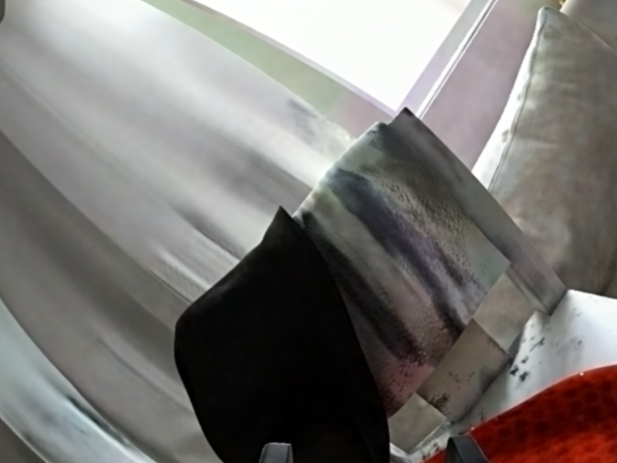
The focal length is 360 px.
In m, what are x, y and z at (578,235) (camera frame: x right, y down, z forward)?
(0.340, 0.006, 0.362)

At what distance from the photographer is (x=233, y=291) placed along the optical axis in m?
0.258

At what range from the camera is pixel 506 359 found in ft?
0.942

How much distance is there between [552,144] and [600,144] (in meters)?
0.080

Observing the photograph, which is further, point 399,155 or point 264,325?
point 399,155

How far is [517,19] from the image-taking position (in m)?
0.724

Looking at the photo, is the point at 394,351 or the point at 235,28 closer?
the point at 394,351

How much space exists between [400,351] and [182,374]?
16.1 cm

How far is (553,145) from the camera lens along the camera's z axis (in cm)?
40.0

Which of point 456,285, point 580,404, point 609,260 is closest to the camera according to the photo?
point 580,404

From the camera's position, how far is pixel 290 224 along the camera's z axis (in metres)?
0.251

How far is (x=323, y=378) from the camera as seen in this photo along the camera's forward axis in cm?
21.6

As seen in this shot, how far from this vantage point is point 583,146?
0.378 metres

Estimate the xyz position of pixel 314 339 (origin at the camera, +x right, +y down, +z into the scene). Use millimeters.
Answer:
(4, 69, 222)

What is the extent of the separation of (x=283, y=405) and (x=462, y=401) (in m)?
0.180

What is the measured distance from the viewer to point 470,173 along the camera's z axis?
277mm
